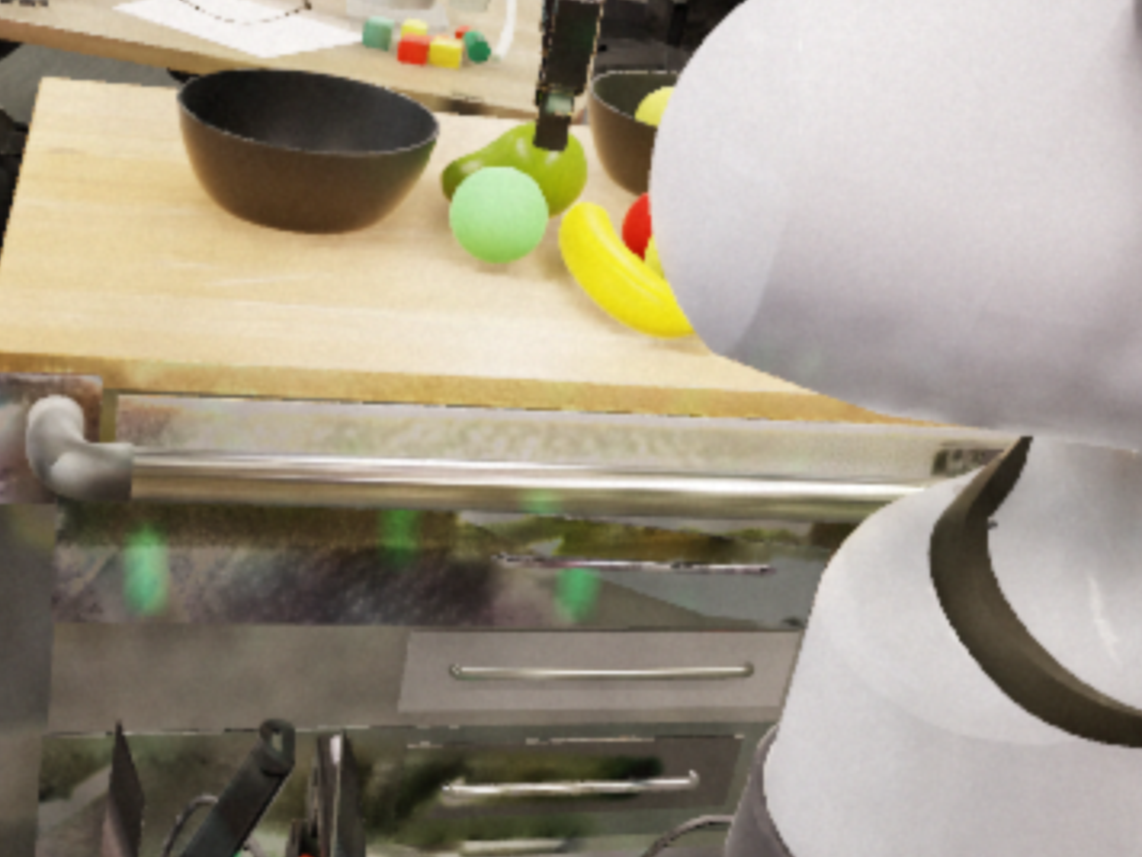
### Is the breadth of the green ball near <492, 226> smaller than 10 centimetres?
Yes

